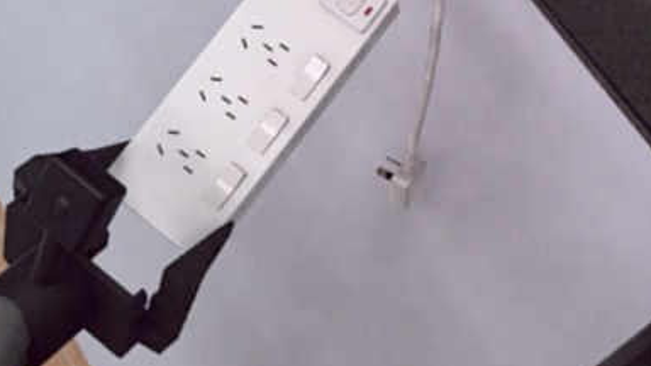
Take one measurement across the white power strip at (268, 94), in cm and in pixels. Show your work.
Actual size ≈ 8.9 cm
Endpoints: (207, 45), (311, 128)
Size in the image = √((311 − 207)² + (128 − 45)²) = 133 px
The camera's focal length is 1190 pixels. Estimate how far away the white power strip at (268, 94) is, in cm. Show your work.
Depth = focal length × actual size / size in the image = 1190 × 8.9 / 133 = 79.6 cm
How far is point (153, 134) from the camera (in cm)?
78.2
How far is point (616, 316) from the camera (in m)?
0.93
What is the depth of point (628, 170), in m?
0.96
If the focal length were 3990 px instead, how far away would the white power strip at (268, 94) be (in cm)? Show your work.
Depth = focal length × actual size / size in the image = 3990 × 8.9 / 133 = 267.0 cm
